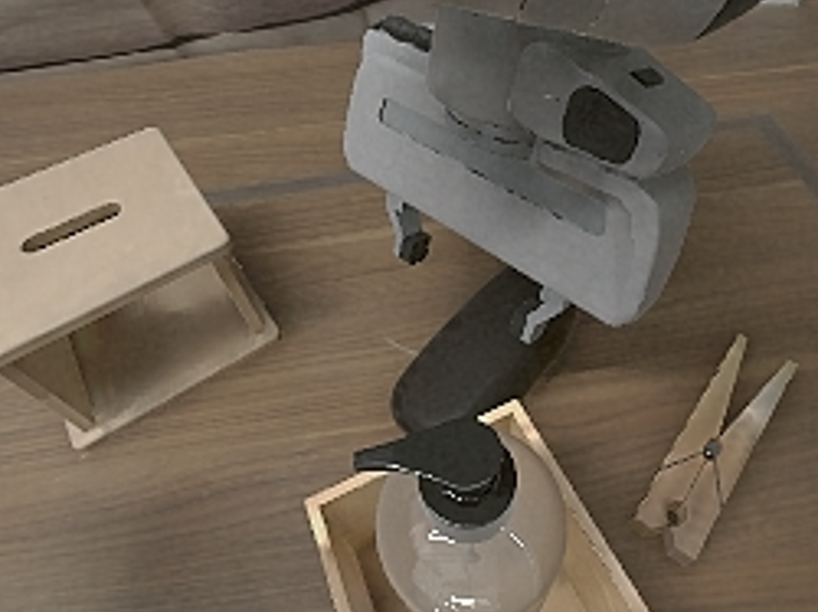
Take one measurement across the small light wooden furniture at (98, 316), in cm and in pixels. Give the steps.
Physical size ≈ 18.2 cm
Edge pixels: (24, 177), (151, 415)
Size in the image = √((151 − 24)² + (415 − 177)²) = 270 px
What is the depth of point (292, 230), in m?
0.483
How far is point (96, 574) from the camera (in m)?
0.317
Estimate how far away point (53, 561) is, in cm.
32.3
